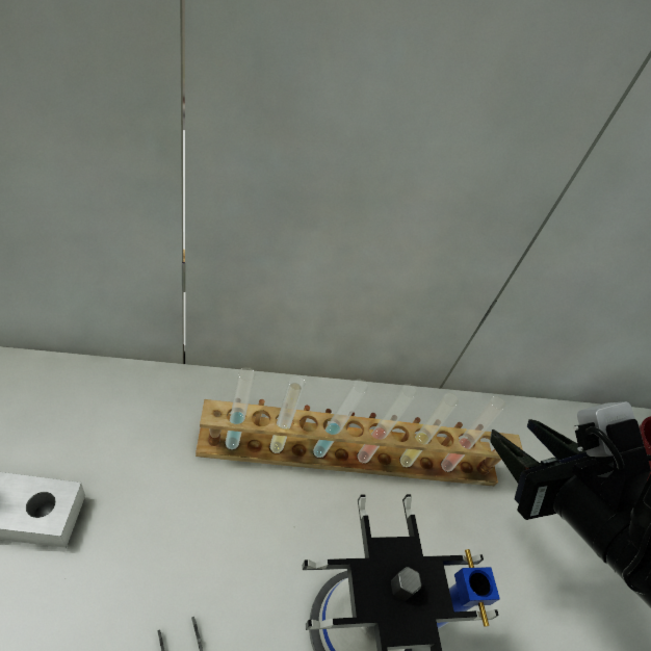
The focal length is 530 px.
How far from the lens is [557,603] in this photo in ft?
2.132

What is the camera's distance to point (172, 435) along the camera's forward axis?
0.694m

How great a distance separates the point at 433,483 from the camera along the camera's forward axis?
28.49 inches

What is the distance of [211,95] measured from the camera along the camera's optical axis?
478mm

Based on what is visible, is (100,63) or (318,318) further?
(318,318)

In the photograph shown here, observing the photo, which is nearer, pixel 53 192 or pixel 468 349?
pixel 53 192

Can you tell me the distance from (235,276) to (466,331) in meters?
0.328

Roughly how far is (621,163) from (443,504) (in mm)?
459

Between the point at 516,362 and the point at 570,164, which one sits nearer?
the point at 570,164

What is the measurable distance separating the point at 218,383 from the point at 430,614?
41.8 centimetres

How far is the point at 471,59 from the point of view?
46.1 centimetres

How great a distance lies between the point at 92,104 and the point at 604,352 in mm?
731

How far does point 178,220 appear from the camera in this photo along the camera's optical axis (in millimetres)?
583

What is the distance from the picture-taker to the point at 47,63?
45.3cm

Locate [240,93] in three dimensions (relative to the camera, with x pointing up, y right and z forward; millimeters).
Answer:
(209, -76, 477)

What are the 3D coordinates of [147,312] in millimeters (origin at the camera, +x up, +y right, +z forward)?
(17, -233, 693)

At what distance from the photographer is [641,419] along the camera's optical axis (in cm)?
87.5
